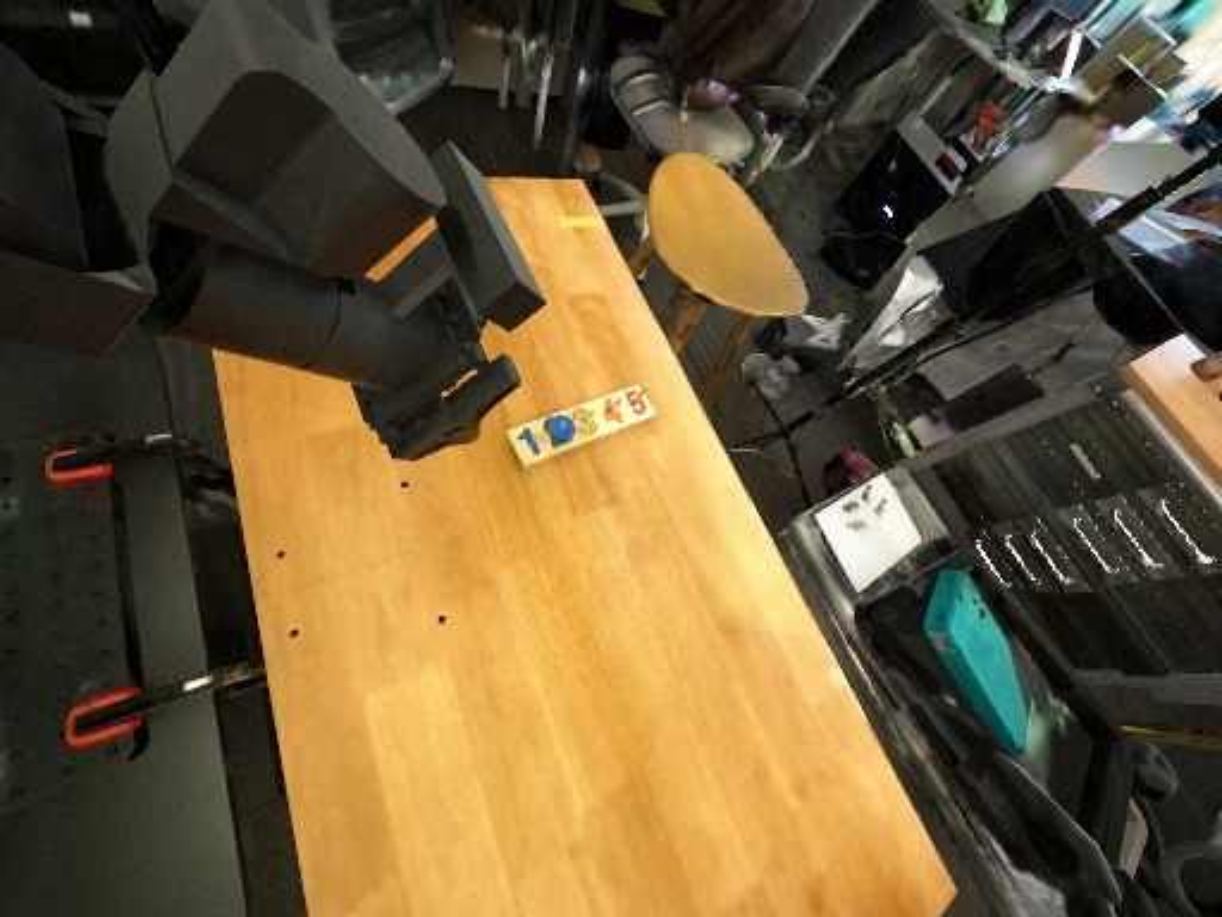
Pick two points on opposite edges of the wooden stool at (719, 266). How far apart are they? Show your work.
Actual size ≈ 29.4 cm
Edge pixels: (673, 291), (777, 236)
Apparent size = √((777 − 673)² + (291 − 236)²) = 118 px
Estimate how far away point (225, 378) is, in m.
0.471
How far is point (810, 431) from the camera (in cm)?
184.7
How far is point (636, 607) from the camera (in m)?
0.510
